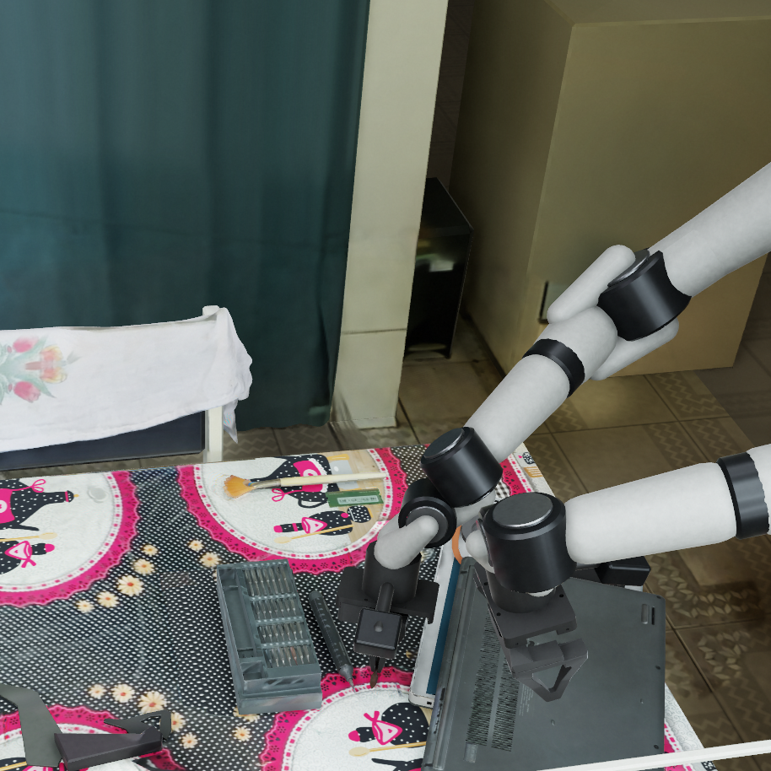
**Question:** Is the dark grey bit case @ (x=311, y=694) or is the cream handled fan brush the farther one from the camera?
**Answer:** the cream handled fan brush

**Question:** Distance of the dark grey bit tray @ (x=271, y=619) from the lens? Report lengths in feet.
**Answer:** around 4.7 feet

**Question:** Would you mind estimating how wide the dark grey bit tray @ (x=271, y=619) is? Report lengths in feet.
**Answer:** around 0.3 feet

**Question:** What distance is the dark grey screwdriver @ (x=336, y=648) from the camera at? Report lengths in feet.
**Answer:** around 4.7 feet

